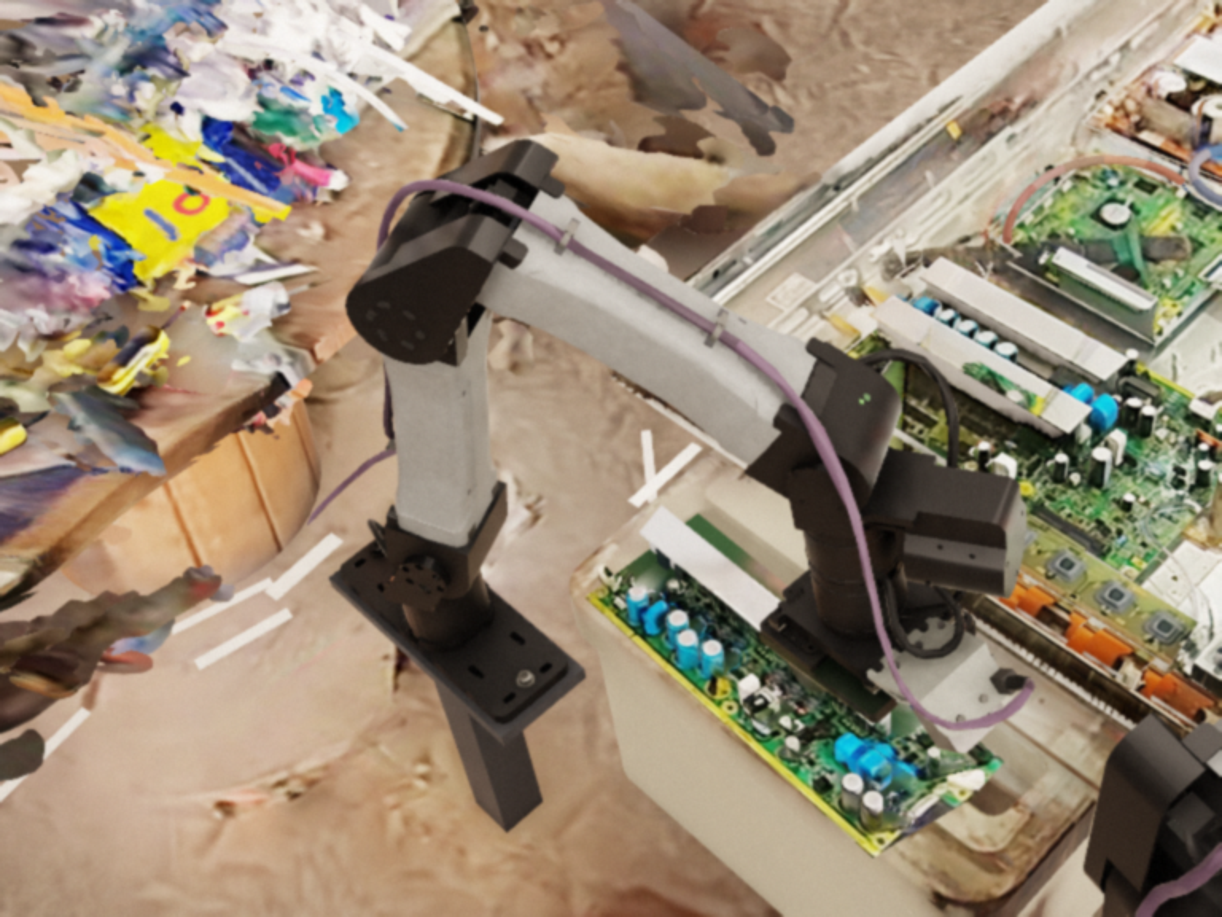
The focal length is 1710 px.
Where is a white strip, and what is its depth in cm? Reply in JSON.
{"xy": [295, 570], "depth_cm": 168.9}
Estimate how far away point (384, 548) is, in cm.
121.6
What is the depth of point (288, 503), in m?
1.689
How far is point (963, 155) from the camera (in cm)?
152.4
